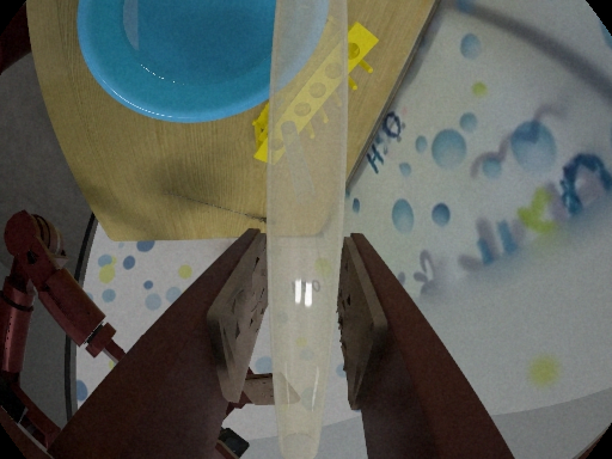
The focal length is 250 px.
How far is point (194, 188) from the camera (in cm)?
46.6
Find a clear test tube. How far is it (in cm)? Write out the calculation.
Location: (295, 240)
Edges: (266, 227), (342, 230)
Apparent span = √((342 - 266)² + (230 - 227)²) = 76 px
Real span ≈ 1.8 cm
Depth = focal length × real span / apparent span = 250 × 1.8 / 76 = 5.9 cm
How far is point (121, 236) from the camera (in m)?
0.53
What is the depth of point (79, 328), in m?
0.21
